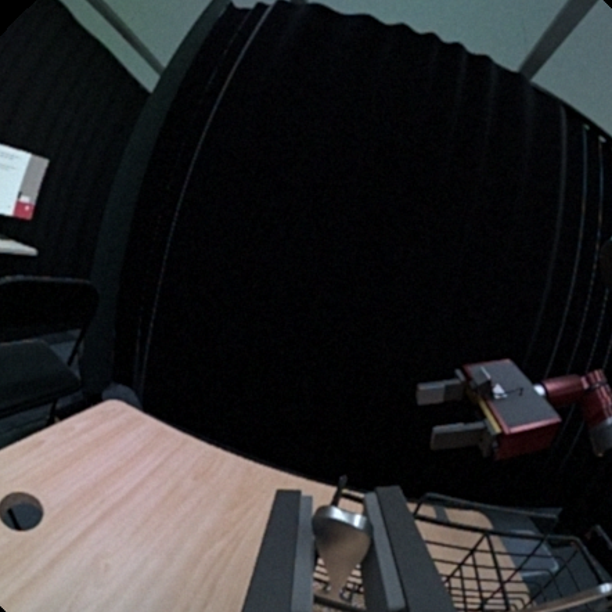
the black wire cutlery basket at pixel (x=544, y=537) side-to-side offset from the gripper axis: Right 0.153 m
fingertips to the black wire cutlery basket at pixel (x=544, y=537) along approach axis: 0.046 m
